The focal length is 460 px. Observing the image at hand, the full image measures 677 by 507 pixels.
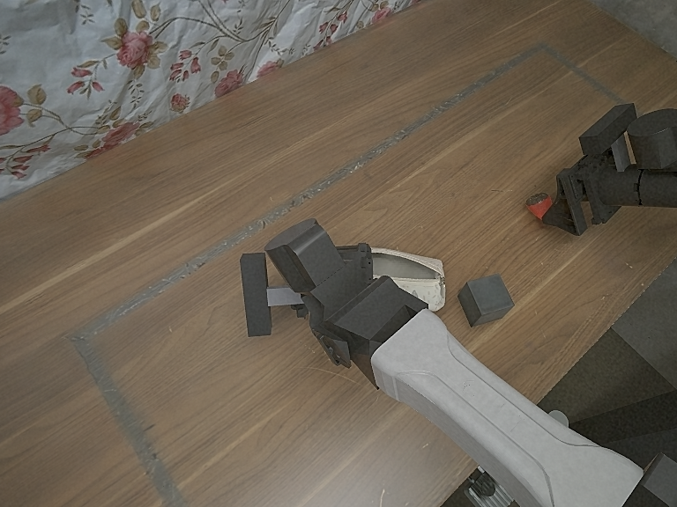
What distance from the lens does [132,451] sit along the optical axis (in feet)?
1.91

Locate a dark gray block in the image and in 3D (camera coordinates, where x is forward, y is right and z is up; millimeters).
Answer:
[484, 292], at (643, 206, -55)

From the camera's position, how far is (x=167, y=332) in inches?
25.78

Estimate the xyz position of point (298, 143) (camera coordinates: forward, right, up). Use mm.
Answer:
(826, -69, 195)

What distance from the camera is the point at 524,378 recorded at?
0.64m

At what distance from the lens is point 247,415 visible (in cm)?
60.6

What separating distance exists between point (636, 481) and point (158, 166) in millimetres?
758

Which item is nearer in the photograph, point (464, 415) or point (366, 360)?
point (464, 415)

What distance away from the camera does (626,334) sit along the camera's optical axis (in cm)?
155.7

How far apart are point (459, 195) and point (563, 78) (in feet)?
1.32

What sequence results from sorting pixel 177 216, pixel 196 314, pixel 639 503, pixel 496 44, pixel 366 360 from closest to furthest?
1. pixel 639 503
2. pixel 366 360
3. pixel 196 314
4. pixel 177 216
5. pixel 496 44

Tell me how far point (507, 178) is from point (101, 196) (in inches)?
26.57

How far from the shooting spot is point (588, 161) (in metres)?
0.61

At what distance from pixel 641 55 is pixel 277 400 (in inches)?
41.35

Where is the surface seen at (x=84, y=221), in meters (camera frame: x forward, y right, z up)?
(0.733, -0.385, 0.049)

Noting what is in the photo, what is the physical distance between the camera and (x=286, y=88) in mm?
888

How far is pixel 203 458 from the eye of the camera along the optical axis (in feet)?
1.91

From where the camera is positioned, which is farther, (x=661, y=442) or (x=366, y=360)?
(x=661, y=442)
